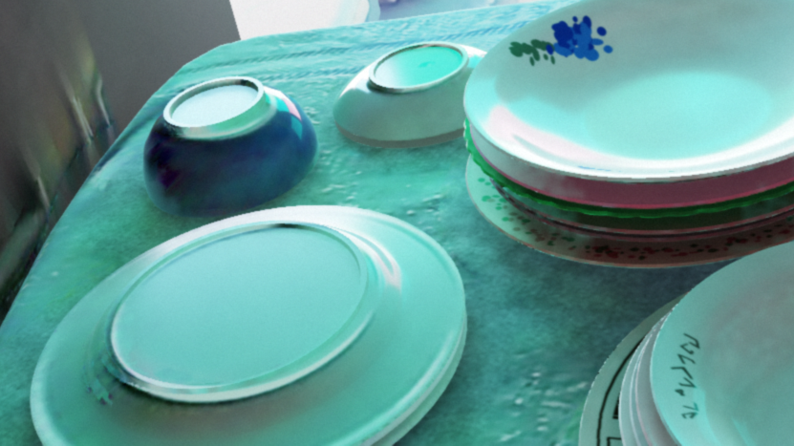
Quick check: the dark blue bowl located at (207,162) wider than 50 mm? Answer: Yes.
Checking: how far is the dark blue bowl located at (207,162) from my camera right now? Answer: ~814 mm.
